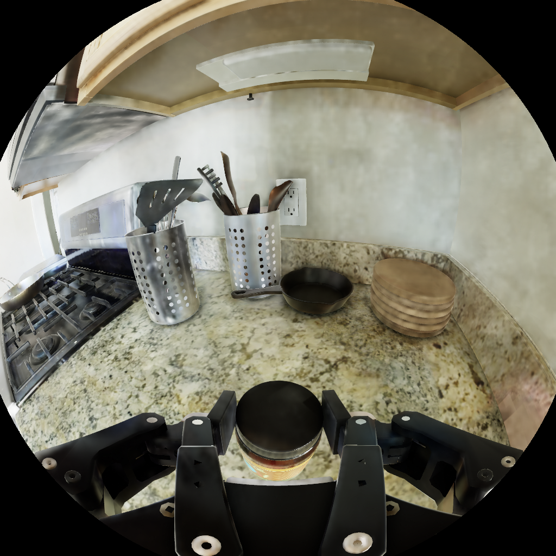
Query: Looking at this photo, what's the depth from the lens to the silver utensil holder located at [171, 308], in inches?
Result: Roughly 14 in from the viewpoint.
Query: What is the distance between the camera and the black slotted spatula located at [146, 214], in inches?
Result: The depth is 10 in.
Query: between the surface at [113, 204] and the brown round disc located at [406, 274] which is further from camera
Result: The surface at [113, 204] is further away.
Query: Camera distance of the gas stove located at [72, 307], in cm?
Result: It's roughly 35 cm from the lens.
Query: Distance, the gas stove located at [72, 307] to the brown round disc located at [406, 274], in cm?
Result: roughly 80 cm
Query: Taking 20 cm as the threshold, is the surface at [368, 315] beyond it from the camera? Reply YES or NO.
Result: YES.
